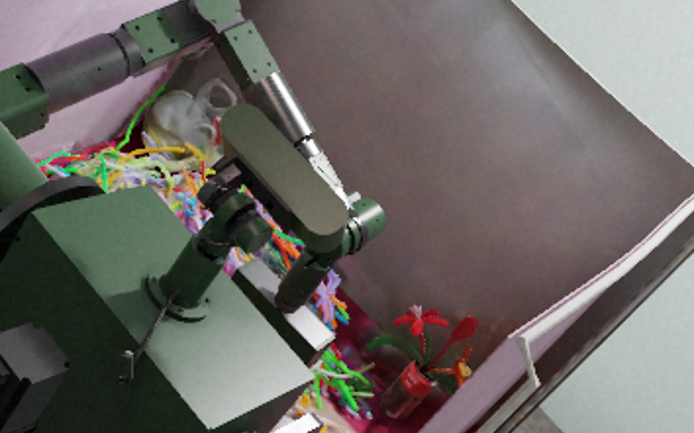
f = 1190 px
the surface at (655, 369) depth beyond the surface at (398, 261) (metres) = 1.33
viewer distance to the flower vase seen at (402, 404) (metres) = 1.90
the surface at (236, 194) distance to camera (metres) = 1.06
the surface at (514, 422) distance to camera (metres) = 1.95
range to the surface at (661, 296) (metres) = 3.32
